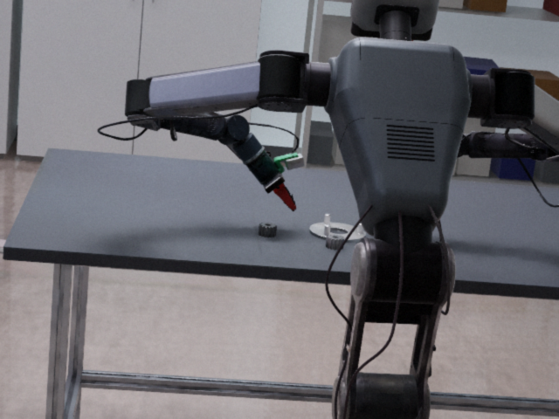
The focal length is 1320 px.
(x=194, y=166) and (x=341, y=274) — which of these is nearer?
(x=341, y=274)

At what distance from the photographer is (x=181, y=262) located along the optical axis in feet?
9.512

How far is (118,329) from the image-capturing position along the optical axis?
15.881 feet

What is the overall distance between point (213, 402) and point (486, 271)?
5.050 ft

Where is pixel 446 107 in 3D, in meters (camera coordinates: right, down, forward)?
(0.332, -0.202, 2.619)

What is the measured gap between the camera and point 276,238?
311.4 cm

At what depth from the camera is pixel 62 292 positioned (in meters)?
3.026

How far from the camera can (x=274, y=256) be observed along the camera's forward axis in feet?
9.803

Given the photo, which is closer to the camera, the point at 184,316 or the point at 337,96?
the point at 337,96

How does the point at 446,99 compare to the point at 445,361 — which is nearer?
the point at 446,99

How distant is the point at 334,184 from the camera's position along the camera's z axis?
11.945ft

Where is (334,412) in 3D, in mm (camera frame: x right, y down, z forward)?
(110, 403, 2620)

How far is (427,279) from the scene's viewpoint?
8.224 ft

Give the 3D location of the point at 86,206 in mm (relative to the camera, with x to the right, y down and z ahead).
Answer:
(-468, -7, 3210)

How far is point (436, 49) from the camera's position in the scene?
2.673 metres

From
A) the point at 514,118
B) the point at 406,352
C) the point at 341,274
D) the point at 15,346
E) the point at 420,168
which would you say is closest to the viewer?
the point at 420,168

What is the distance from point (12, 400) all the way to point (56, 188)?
1.114 metres

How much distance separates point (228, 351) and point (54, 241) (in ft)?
6.214

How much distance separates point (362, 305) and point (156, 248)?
60.2 cm

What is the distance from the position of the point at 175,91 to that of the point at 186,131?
236mm

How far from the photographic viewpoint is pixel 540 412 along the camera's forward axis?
3914 mm

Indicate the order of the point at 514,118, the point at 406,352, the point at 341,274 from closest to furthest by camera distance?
the point at 514,118 → the point at 341,274 → the point at 406,352

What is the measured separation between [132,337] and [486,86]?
2.385m
